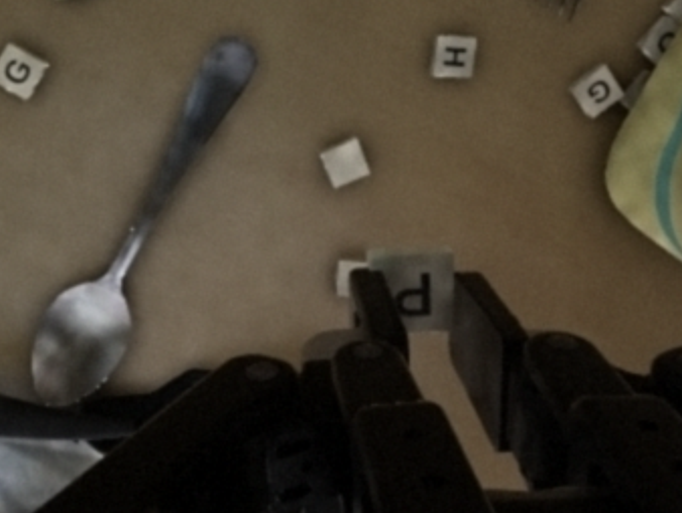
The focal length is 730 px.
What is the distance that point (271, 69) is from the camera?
32.8 centimetres

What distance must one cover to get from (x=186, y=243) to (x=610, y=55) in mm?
225

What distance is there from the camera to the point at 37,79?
0.305 metres

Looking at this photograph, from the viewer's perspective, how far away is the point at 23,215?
334 millimetres

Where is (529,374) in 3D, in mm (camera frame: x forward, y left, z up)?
(128, -30, -18)

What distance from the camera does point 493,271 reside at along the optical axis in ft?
1.278

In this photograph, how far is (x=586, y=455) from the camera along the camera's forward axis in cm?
10.5

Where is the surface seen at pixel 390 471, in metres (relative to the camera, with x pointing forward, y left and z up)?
(0.091, -0.005, -0.024)

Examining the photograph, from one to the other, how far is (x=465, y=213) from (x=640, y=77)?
0.349ft

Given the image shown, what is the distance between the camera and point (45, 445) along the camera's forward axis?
14.59 inches

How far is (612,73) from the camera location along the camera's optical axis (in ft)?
1.180

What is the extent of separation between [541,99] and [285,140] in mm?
127

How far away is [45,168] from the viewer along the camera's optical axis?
327 millimetres

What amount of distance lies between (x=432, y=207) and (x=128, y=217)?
0.150 m
